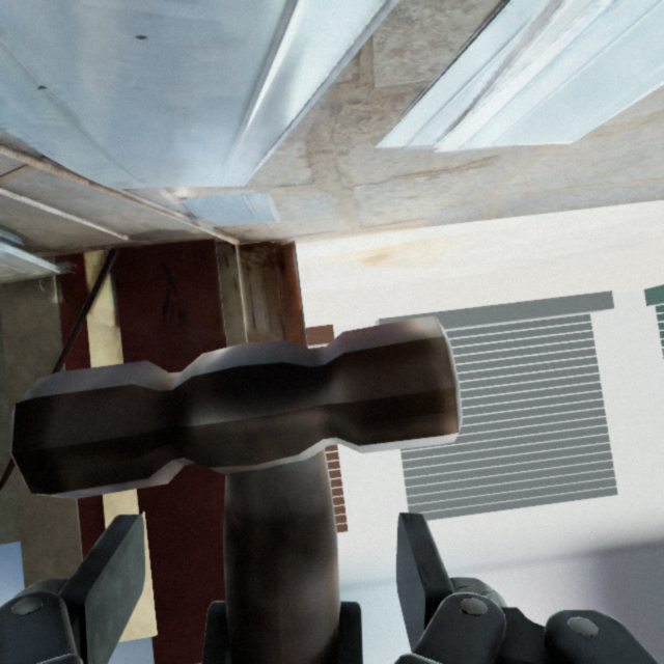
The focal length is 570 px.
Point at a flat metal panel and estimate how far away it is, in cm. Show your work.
Pixel: (226, 213)
Edge pixels: (190, 213), (269, 208)
Span in the image = sqrt((269 - 190)**2 + (213 - 208)**2) = 79 px
Actual span ~ 19.7 cm
Depth = focal length * actual span / span in the image = 570 * 19.7 / 79 = 142.1 cm
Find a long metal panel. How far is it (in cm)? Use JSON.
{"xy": [588, 88], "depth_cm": 95.8}
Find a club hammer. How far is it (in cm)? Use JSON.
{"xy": [393, 398], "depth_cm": 12.4}
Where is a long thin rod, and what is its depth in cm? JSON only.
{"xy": [114, 231], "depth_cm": 147.3}
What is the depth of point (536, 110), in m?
1.02
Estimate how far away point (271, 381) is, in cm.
12.8
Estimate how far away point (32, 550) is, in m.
1.61
